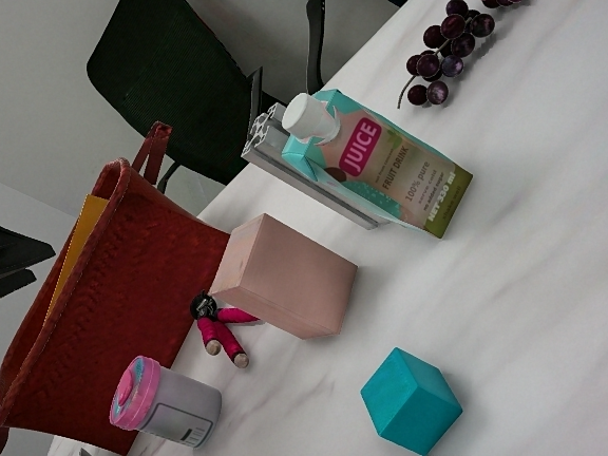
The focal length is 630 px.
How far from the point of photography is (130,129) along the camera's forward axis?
6.373ft

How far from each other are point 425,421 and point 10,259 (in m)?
0.406

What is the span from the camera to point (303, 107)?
411mm

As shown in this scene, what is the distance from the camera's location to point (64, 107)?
190.1cm

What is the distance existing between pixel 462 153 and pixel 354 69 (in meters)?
0.314

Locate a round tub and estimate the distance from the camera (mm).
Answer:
(194, 400), 636 mm

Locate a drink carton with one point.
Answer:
(386,177)

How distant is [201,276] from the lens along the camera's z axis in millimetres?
839

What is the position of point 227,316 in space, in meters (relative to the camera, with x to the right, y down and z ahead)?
(-0.086, 0.099, 0.712)

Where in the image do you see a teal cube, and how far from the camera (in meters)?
(410, 414), 0.361 meters

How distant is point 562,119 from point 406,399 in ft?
0.684

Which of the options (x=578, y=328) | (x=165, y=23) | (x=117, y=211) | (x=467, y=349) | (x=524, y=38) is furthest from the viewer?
(x=165, y=23)

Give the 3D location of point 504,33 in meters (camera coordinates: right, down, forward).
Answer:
(0.165, -0.160, 0.520)

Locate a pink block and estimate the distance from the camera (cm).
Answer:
(299, 270), 51.5 cm

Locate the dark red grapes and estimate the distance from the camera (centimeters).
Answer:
[454, 49], 53.5 centimeters

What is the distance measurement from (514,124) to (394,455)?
0.244 m

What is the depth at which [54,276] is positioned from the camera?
0.977 meters

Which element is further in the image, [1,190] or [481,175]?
[1,190]

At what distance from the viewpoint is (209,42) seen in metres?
1.513

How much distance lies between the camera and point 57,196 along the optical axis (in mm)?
2246

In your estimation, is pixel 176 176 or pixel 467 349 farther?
pixel 176 176

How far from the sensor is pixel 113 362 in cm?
80.4

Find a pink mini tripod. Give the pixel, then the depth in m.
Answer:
[209, 311], 0.741 m
